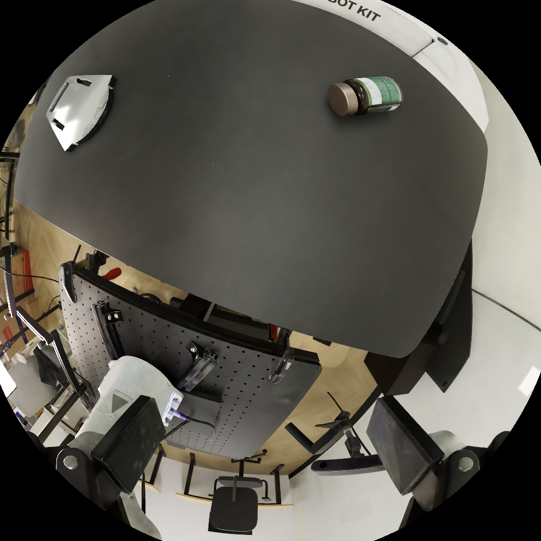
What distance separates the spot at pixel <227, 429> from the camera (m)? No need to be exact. Looks like 0.45 m.
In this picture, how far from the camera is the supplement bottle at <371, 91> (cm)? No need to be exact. About 18 cm.
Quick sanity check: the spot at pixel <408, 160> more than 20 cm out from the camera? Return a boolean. true
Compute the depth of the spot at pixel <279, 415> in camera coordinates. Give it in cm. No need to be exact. I'd say 43 cm.
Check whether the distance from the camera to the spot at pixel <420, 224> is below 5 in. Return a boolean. false
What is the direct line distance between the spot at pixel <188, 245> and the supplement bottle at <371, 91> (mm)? Straight line: 370 mm.
